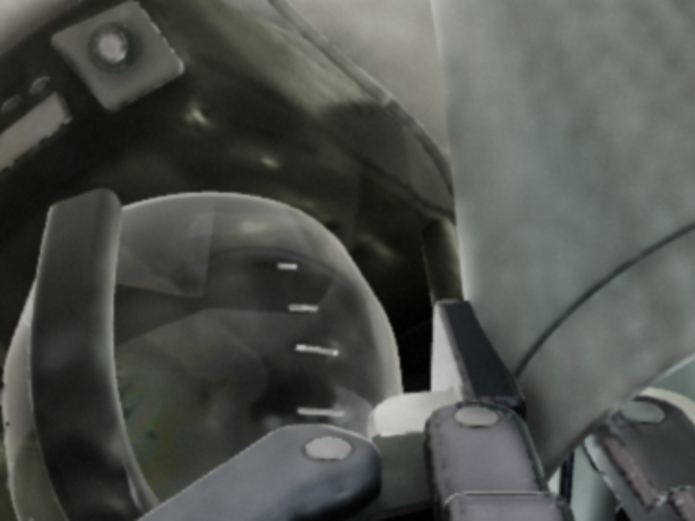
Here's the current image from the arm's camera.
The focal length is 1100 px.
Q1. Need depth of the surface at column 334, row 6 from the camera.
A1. 0.418 metres

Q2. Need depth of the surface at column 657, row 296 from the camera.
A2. 0.124 metres

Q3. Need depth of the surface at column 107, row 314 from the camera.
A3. 0.299 metres

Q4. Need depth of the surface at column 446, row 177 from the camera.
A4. 0.429 metres

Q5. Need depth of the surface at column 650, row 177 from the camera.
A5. 0.134 metres

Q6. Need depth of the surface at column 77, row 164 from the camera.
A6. 0.382 metres

